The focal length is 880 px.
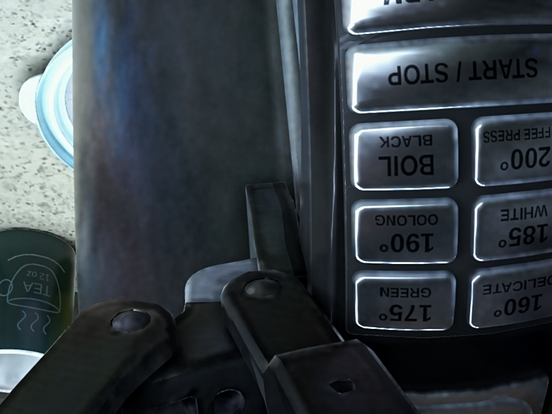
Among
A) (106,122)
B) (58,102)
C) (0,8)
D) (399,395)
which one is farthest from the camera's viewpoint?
(58,102)

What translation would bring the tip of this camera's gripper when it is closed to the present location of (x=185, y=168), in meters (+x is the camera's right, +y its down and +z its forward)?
(-0.040, -0.011, 0.017)

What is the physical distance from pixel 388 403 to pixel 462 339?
3.3 centimetres

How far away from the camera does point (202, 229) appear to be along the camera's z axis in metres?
0.18

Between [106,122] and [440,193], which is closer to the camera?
[440,193]

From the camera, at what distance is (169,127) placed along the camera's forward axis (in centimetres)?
19.6

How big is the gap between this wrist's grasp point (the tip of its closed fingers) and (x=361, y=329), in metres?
0.05

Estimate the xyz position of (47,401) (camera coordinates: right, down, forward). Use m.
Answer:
(-0.027, 0.023, 0.102)

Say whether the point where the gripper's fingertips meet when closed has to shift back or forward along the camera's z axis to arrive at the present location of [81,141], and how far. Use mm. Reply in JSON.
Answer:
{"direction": "forward", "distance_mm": 56}

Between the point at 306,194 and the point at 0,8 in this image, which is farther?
the point at 0,8

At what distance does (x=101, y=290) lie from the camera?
20.1 centimetres

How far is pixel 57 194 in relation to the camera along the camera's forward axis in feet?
2.19

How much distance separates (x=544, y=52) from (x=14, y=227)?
0.64 meters

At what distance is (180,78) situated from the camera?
0.20 m

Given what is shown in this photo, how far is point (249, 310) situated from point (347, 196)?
0.02 meters

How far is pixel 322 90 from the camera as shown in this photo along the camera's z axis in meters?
0.12

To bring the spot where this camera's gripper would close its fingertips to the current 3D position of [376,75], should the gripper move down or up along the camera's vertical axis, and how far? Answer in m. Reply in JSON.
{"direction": "up", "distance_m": 0.019}

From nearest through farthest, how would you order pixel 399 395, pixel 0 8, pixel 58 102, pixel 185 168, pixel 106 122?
1. pixel 399 395
2. pixel 185 168
3. pixel 106 122
4. pixel 0 8
5. pixel 58 102

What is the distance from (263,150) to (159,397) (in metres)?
0.08

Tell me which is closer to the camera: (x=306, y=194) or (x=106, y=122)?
(x=306, y=194)

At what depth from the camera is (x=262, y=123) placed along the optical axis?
0.18 m

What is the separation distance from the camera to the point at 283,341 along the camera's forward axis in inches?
4.39

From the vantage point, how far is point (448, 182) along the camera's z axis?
11.3cm

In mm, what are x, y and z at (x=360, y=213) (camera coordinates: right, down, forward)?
(11, 1, 115)

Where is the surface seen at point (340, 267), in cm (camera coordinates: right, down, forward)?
(0.9, 0.8, 12.0)

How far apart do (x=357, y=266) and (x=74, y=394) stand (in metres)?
0.04

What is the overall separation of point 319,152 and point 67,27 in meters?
0.43
